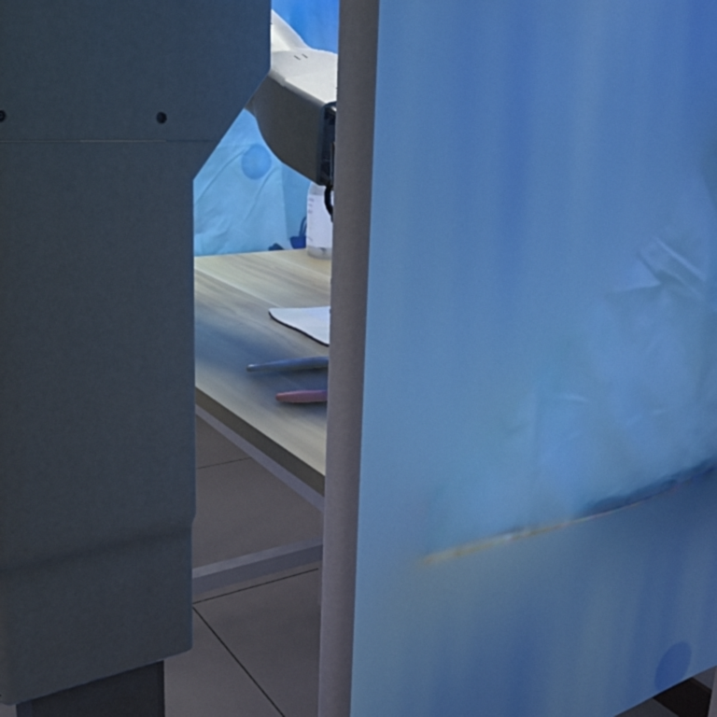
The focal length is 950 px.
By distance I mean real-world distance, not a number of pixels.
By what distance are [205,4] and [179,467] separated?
1.093ft

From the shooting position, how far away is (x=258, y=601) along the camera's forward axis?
1.959 meters

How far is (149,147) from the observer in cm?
64.1

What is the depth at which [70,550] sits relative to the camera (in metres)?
0.693

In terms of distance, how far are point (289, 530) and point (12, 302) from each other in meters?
1.708

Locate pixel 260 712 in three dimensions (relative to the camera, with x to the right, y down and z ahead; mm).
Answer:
(-167, 607, 1621)

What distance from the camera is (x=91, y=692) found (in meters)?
0.767

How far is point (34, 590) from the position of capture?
2.274 ft

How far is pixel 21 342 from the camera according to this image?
2.066ft

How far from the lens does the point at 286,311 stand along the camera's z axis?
126.1 cm

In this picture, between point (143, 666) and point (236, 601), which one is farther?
point (236, 601)

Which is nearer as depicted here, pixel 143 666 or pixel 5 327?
pixel 5 327

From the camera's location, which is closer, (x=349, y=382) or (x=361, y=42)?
(x=361, y=42)

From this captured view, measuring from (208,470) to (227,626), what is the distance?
766 mm

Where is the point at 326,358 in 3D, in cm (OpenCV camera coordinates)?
(-3.6, 0.1, 104.8)

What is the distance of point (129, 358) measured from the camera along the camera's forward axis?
67.4 cm

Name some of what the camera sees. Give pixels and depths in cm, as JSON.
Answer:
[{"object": "white brush wrap", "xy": [313, 327], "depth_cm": 119.5}, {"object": "slender reddish purple stick", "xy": [298, 396], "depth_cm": 93.2}]

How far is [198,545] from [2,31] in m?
1.731
